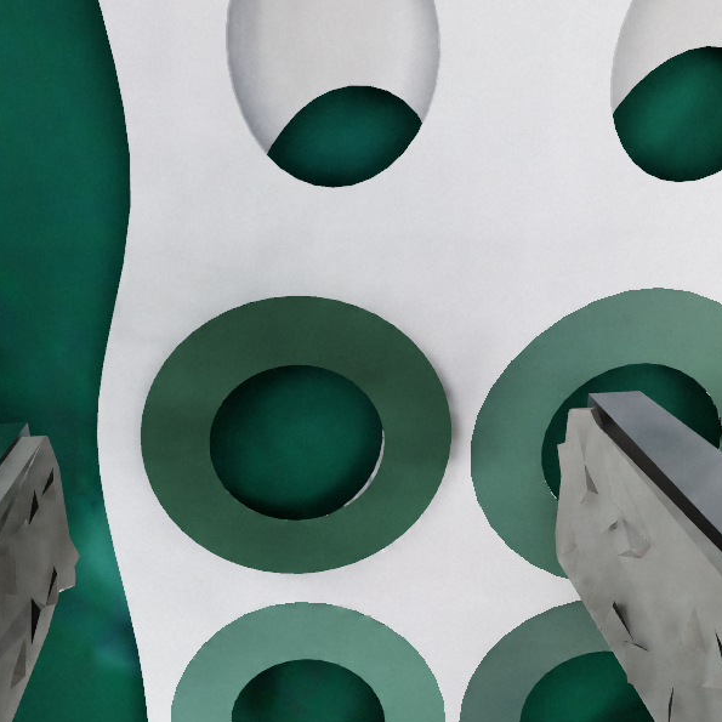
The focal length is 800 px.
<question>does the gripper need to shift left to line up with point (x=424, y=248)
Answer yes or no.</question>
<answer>No.</answer>
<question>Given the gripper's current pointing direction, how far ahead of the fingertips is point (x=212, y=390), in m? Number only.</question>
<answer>0.013</answer>
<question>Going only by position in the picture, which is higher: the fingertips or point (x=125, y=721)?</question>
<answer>The fingertips.</answer>
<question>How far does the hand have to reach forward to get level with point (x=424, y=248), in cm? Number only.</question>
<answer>1.2</answer>
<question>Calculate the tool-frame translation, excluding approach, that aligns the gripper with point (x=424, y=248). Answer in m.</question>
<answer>0.011 to the right, then 0.019 up</answer>
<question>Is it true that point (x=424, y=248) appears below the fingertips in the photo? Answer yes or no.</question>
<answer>No.</answer>
